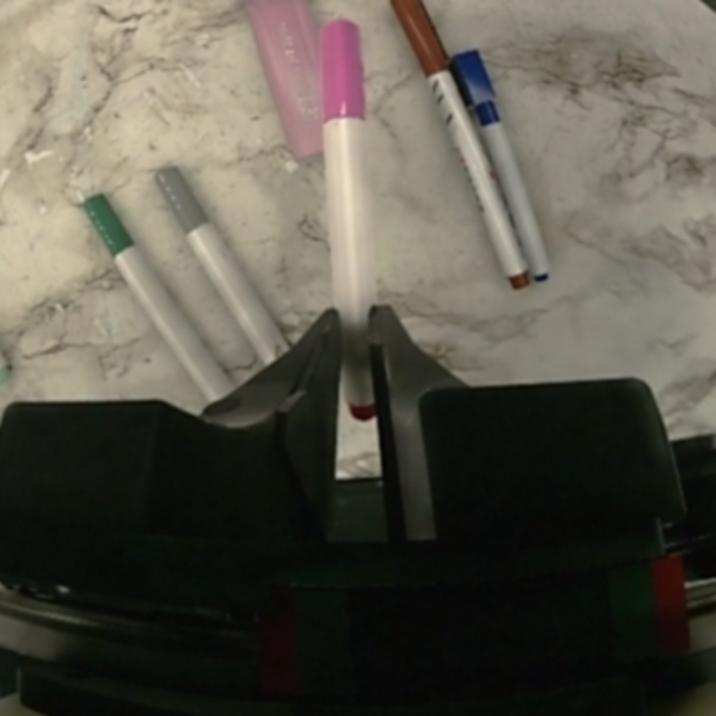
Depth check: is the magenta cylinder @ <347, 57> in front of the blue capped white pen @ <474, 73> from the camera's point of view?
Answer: yes
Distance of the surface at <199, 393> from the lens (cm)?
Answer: Maybe 22.9 cm.
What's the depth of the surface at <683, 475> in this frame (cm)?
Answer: Maybe 23.1 cm.
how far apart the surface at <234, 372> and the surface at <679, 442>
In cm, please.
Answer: My estimate is 25.2 cm.
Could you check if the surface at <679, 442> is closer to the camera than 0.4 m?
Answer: yes
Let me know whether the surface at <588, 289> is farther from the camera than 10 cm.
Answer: yes
